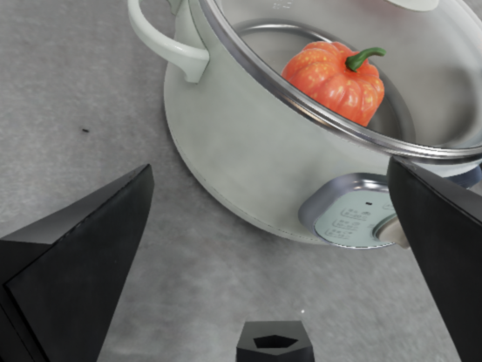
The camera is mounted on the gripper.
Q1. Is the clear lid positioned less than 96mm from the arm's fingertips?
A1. no

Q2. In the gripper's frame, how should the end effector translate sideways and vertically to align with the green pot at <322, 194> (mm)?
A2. Move the gripper 32mm right and 45mm down.

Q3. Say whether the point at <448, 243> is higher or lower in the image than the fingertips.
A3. In the image, the point at <448, 243> appears lower than the fingertips.

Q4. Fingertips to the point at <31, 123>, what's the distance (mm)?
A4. The gap is 224mm.

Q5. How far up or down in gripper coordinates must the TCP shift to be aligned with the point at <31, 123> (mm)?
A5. It's 38mm down.

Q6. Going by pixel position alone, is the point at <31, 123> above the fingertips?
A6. Yes.

